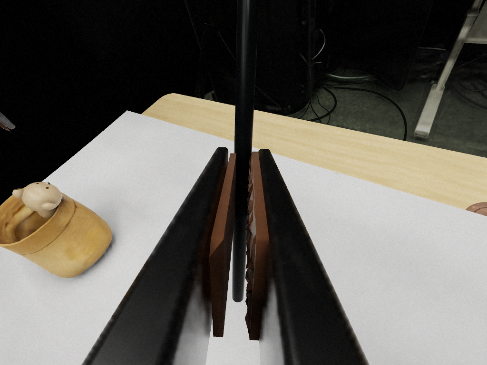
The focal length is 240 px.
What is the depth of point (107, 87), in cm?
121.2
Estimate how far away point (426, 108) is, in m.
1.225
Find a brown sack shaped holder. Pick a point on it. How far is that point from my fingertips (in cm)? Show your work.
Where the fingertips would meet: at (242, 184), depth ≈ 8.7 cm
Brown sack shaped holder: at (85, 236), depth ≈ 24.9 cm
Ahead = object depth - fingertip depth = 24.9 - 8.7 = 16.2 cm
Right of the fingertips ≈ -16.1 cm
Down from the fingertips ≈ 5.5 cm
Straight-line distance = sqrt(ahead^2 + right^2 + down^2) = sqrt(16.2^2 + (-16.1)^2 + 5.5^2) = 23.5 cm
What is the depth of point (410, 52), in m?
1.215
